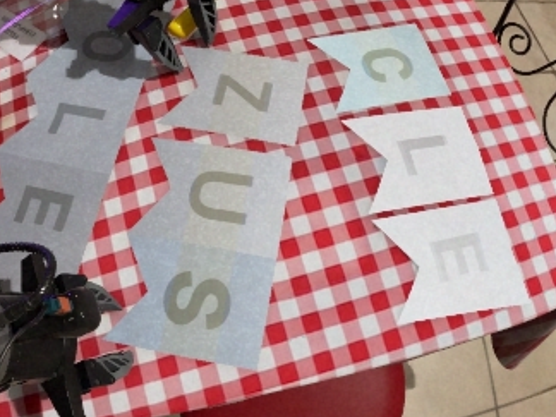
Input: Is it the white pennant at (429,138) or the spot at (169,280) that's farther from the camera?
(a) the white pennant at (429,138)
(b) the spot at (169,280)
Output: (a) the white pennant at (429,138)
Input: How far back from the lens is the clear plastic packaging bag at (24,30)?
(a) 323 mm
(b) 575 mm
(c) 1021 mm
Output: (b) 575 mm
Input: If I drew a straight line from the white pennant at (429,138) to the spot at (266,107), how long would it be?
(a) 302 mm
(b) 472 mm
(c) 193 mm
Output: (c) 193 mm
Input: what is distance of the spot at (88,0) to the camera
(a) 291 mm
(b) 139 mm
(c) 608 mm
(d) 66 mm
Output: (c) 608 mm
